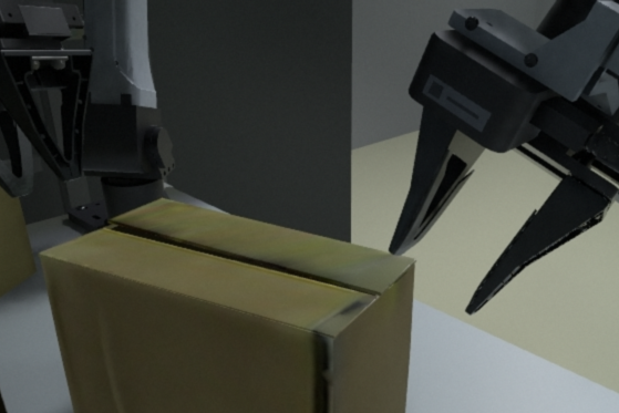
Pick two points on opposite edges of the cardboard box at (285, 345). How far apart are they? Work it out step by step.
Actual size ~ 22.4 cm
Edge pixels: (55, 328), (409, 355)
Size in pixels = sqrt((409 - 55)**2 + (355 - 328)**2) = 355 px
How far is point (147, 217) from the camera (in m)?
0.422
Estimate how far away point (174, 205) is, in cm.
44.4
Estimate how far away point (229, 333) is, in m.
0.326
